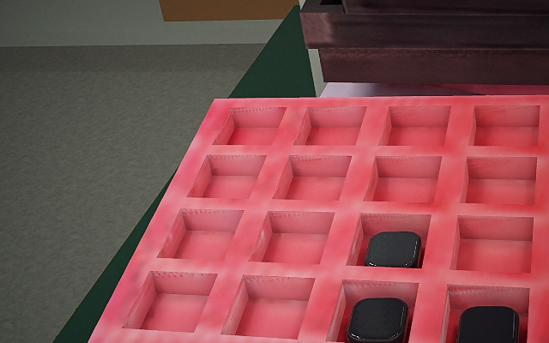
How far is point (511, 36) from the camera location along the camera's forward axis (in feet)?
3.402

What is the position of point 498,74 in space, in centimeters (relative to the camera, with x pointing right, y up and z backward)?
(20.7, 9.0, -106.7)

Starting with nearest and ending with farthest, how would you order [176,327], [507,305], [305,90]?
[507,305], [176,327], [305,90]

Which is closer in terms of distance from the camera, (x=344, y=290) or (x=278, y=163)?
(x=344, y=290)

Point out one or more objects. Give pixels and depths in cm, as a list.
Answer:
- stacked tray [387,64]: 110.4 cm

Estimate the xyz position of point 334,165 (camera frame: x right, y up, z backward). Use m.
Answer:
(0.049, 0.005, -0.942)

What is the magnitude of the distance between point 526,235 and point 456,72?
0.290 meters

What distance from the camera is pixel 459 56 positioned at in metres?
1.071

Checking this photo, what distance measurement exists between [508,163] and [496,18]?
7.57 inches

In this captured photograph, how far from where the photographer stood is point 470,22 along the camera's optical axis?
41.10 inches

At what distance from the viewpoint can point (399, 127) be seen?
99.9cm

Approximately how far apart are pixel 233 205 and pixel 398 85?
0.352 metres

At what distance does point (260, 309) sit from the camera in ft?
2.683

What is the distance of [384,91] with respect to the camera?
1.187m

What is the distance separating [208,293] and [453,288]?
181 mm

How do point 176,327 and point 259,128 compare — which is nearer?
point 176,327

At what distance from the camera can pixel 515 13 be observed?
1012 mm

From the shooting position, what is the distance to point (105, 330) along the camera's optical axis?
794mm
